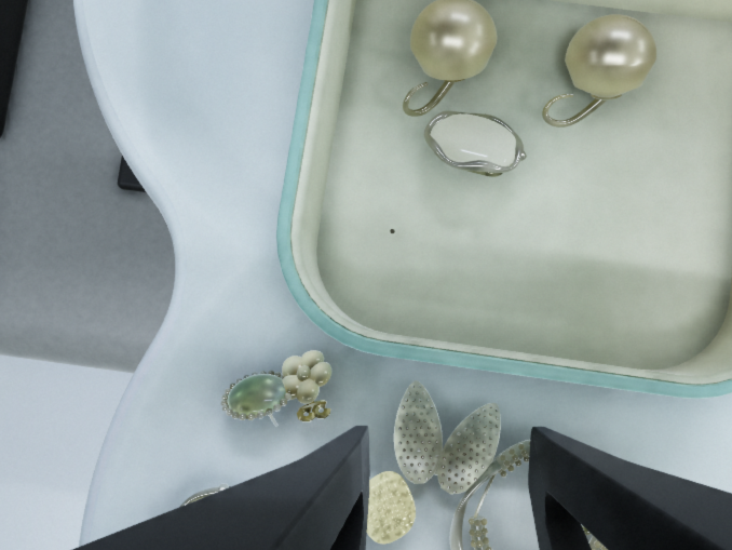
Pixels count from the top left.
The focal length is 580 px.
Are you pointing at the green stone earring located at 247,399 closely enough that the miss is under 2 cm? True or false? false
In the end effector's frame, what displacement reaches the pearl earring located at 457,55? That's 0.2 cm right, 8.1 cm up and 2.7 cm forward.
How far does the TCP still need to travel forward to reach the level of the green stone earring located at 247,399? The green stone earring located at 247,399: 1.2 cm.
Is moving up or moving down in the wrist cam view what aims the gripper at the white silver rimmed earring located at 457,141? That's a move up.
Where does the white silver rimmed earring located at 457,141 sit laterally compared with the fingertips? Approximately 0.2 cm right.
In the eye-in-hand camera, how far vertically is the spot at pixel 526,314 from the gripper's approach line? Around 2.3 cm up, I think.
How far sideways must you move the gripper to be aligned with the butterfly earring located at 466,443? It comes to 0.5 cm right.
